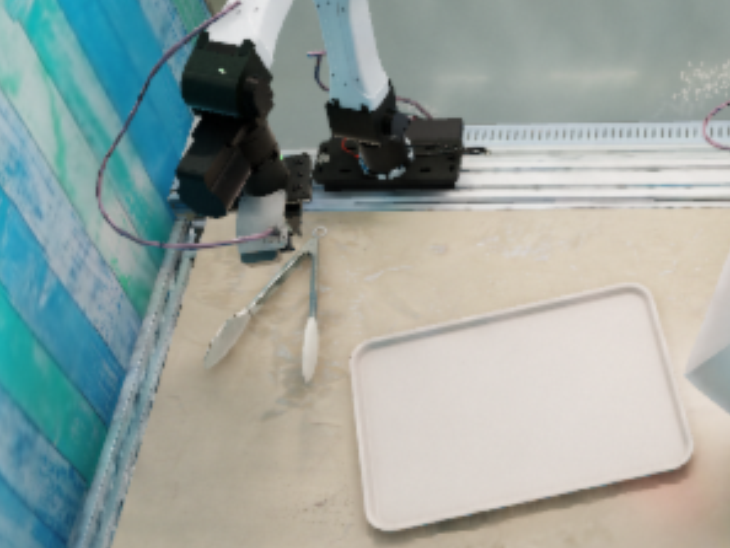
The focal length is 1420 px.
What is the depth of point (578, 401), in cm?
165.5
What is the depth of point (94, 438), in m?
1.736
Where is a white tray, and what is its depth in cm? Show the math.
Pixel: (564, 391)
Opposite edges: (356, 440), (672, 371)
Apparent span = √((672 − 356)² + (440 − 371)²) = 323 px
True span ≈ 37.9 cm
Distance = focal length × true span / apparent span = 1420 × 37.9 / 323 = 166.6 cm
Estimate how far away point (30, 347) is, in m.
1.589
